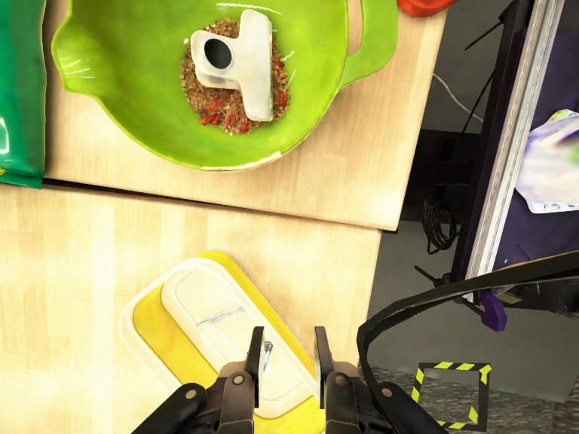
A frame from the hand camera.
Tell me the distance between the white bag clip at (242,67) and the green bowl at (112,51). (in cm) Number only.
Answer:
10.1
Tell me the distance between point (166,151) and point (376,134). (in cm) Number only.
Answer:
21.1
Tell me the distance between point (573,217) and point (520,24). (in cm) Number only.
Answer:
38.3
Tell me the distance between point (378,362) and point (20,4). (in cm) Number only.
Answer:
179.6
